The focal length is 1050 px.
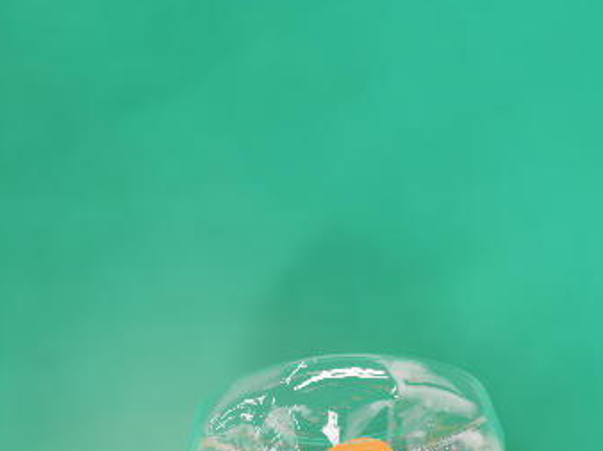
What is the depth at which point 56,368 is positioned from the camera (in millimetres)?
242

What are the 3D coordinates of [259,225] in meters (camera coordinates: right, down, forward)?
(-0.010, 0.000, 0.245)

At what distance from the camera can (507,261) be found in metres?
0.258

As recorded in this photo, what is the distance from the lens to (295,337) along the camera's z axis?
25.1 cm

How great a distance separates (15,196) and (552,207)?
0.127m

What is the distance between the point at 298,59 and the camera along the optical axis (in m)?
0.239

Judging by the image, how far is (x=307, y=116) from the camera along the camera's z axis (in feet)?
0.795

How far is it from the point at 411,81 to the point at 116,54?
0.222 ft

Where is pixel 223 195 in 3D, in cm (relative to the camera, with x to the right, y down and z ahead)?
(-1.8, -0.7, 24.2)

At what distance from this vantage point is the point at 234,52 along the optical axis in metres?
0.236

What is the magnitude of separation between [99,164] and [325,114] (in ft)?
0.172

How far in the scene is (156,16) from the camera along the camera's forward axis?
9.13 inches

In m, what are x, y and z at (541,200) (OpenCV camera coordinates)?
(0.059, -0.006, 0.257)

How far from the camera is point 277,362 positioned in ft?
0.825

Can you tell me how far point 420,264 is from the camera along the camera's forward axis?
9.99 inches
